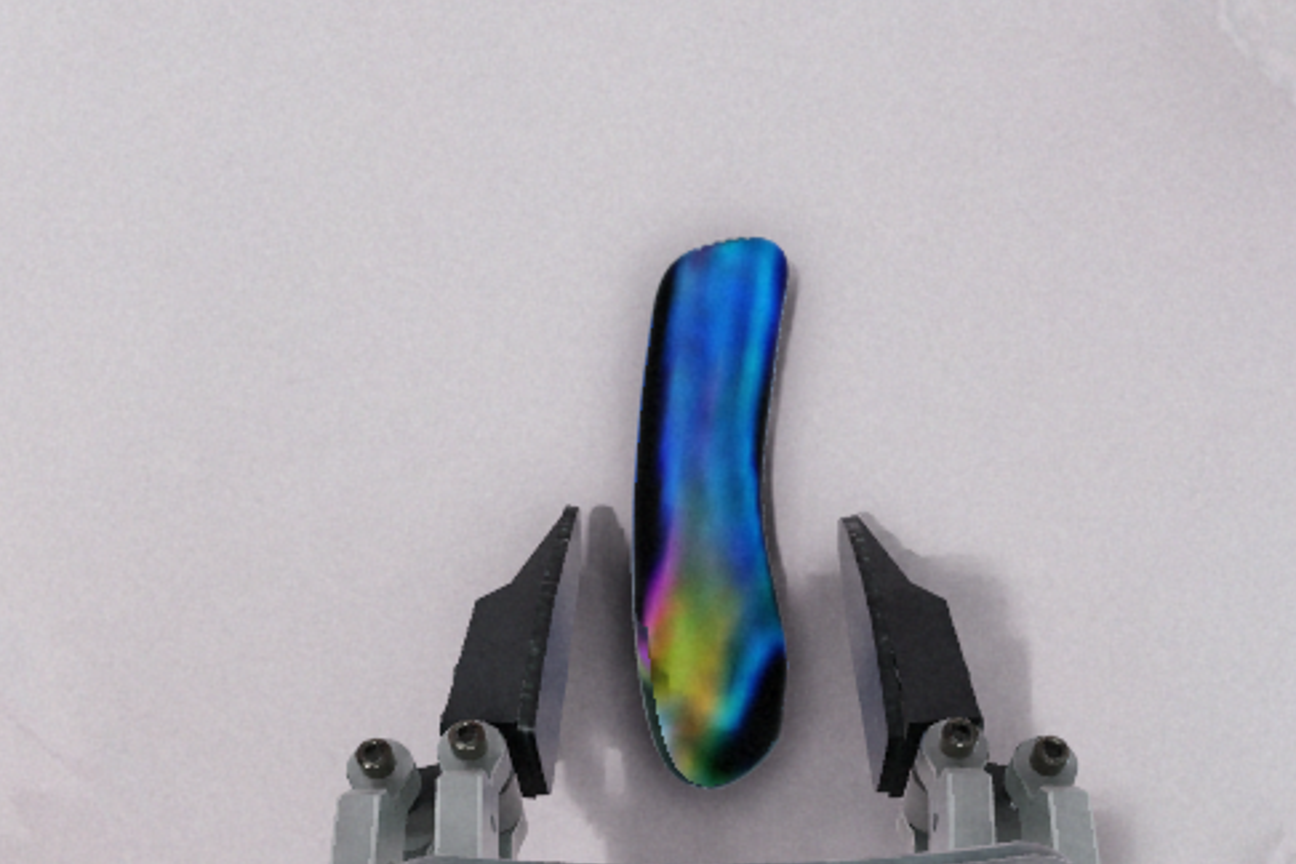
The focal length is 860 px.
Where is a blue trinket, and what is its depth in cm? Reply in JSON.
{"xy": [718, 425], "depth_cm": 17.0}
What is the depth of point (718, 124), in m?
0.190
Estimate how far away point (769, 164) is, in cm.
19.0
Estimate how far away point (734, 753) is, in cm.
17.0
